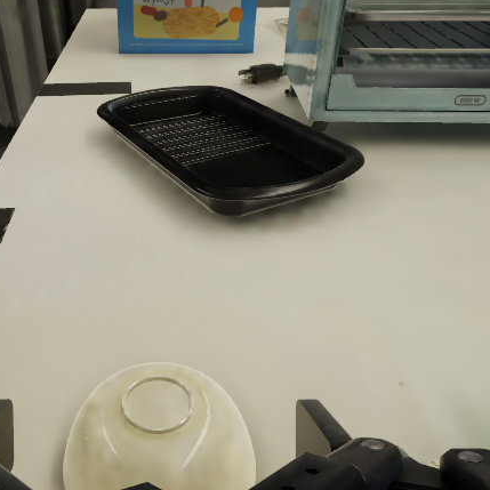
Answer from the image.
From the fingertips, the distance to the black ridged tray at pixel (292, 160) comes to 14.1 inches.
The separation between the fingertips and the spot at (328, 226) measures 10.2 inches.
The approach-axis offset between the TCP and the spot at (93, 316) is 5.4 inches.
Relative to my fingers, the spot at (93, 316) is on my left.
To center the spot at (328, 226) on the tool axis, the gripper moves 4.7 inches to the right and 2.5 inches up.
